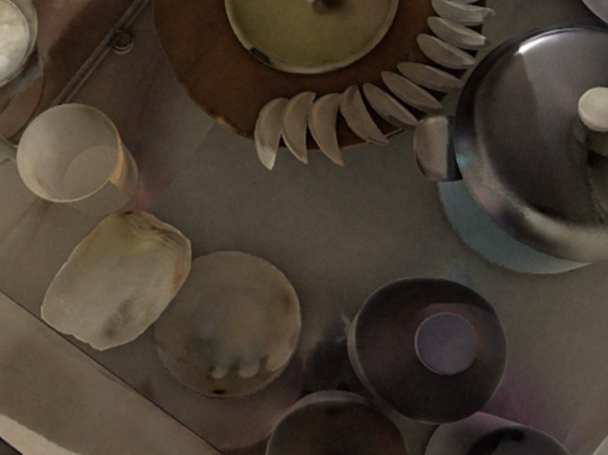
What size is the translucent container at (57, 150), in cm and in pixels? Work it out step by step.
Physical span ≈ 14.6 cm
Opposite edges: (22, 136), (138, 177)
Span in the image = √((138 − 22)² + (177 − 136)²) = 123 px
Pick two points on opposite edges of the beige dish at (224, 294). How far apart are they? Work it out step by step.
Physical span ≈ 17.3 cm
Opposite edges: (190, 391), (270, 263)
Span in the image = √((270 − 190)² + (391 − 263)²) = 151 px
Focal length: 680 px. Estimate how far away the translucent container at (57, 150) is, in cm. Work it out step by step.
Depth = focal length × physical span / span in the image = 680 × 14.6 / 123 = 80.7 cm
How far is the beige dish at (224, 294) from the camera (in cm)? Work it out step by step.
Depth = focal length × physical span / span in the image = 680 × 17.3 / 151 = 77.9 cm
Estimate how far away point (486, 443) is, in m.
0.600
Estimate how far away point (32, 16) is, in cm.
91.6
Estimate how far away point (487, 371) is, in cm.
56.4
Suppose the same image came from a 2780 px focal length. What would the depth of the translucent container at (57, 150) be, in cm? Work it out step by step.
Depth = focal length × physical span / span in the image = 2780 × 14.6 / 123 = 330.0 cm
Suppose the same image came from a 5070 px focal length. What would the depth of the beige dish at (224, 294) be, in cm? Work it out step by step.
Depth = focal length × physical span / span in the image = 5070 × 17.3 / 151 = 580.9 cm
